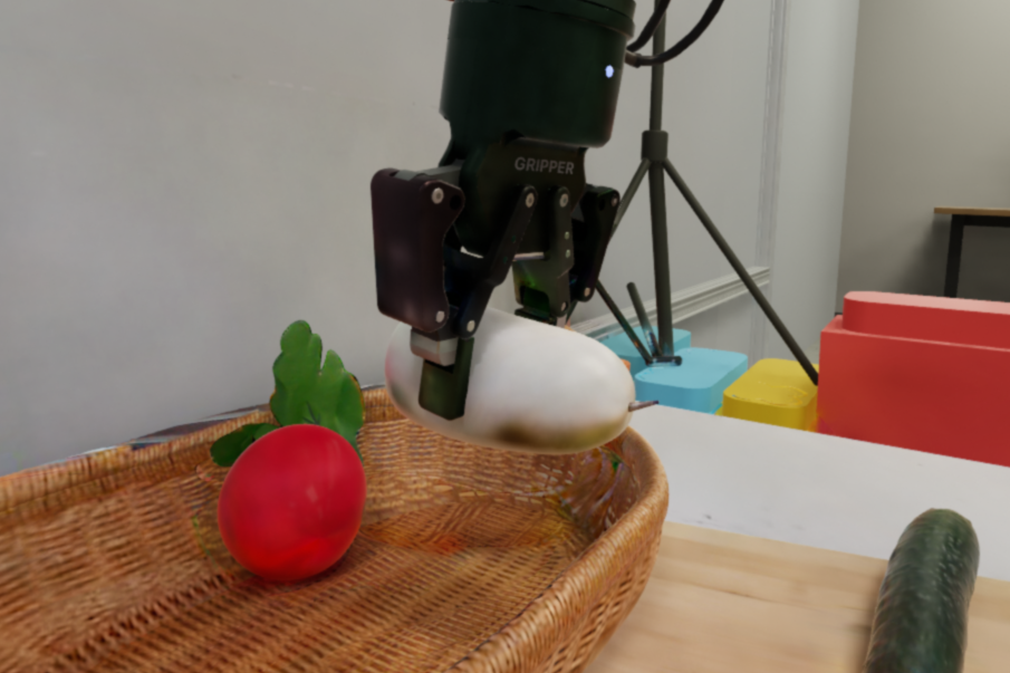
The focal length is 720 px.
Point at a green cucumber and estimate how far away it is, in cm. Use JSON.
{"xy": [920, 634], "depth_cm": 29.3}
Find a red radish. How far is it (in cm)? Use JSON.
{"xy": [285, 503], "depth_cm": 34.8}
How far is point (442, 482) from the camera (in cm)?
47.0
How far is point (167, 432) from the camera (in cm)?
40.7
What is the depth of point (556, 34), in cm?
26.9
